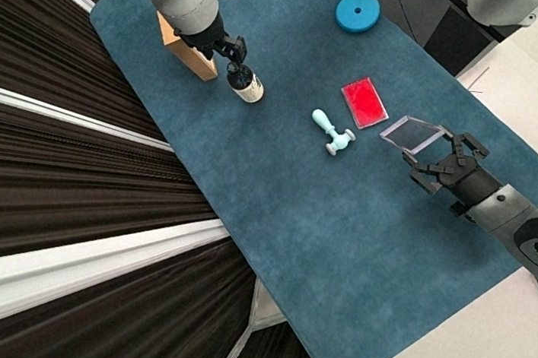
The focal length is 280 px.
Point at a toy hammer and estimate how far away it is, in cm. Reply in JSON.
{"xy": [338, 139], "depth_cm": 71.5}
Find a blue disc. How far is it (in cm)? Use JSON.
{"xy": [361, 3], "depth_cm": 78.3}
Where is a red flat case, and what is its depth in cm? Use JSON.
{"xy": [358, 99], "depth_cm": 74.6}
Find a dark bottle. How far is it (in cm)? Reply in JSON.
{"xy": [254, 87], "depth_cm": 72.0}
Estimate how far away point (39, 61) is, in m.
0.76
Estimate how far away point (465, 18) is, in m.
0.73
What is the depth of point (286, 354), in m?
0.90
